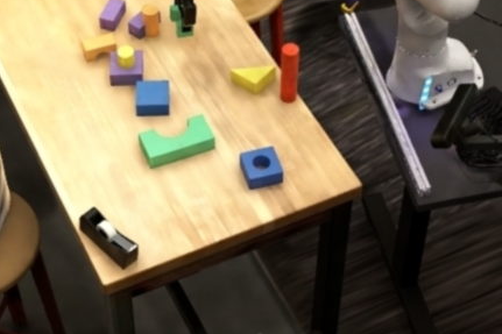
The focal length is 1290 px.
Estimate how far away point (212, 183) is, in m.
2.777
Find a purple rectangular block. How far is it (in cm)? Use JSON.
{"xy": [110, 19], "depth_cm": 307.9}
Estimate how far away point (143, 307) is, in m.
3.731
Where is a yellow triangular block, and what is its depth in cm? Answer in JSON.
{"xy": [257, 77], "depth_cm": 292.4}
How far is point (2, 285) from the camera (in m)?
2.993
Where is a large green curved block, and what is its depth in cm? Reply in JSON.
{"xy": [151, 148], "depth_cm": 280.2}
